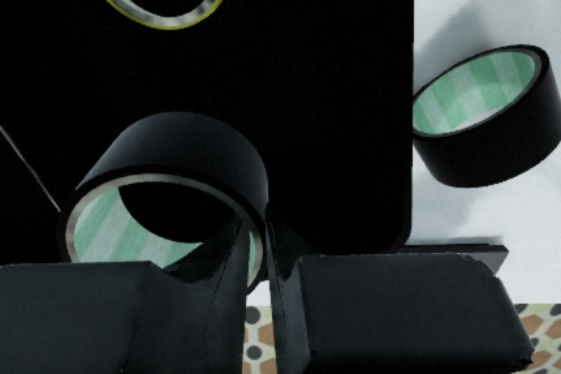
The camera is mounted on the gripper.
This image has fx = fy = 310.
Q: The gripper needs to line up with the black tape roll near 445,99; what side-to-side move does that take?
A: Right: 15.3 centimetres.
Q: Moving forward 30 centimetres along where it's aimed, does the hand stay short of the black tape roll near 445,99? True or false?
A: False.
